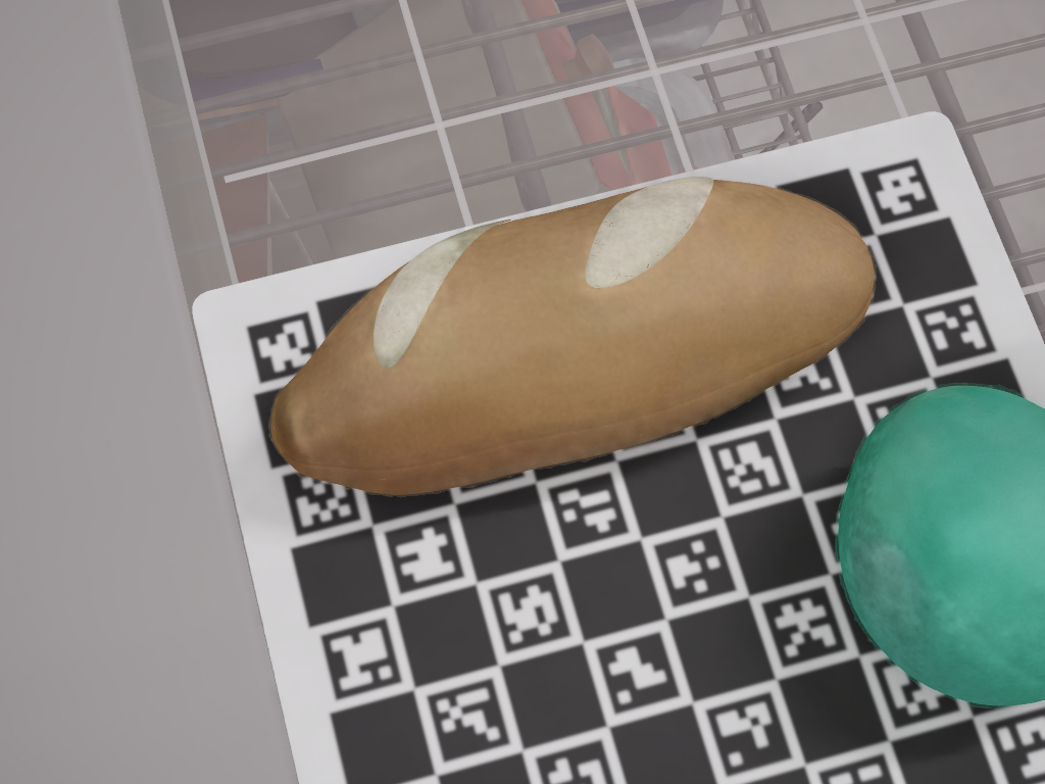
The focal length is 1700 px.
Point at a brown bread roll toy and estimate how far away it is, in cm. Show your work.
Pixel: (418, 391)
Endpoints: (270, 408), (874, 258)
Size in the image = sqrt((874 - 270)**2 + (408 - 258)**2) = 622 px
Real size ~ 13.8 cm
Distance from the camera = focal length * real size / size in the image = 1700 * 13.8 / 622 = 37.7 cm
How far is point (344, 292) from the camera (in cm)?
42.1
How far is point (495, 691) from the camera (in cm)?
38.5
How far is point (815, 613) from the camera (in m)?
0.392
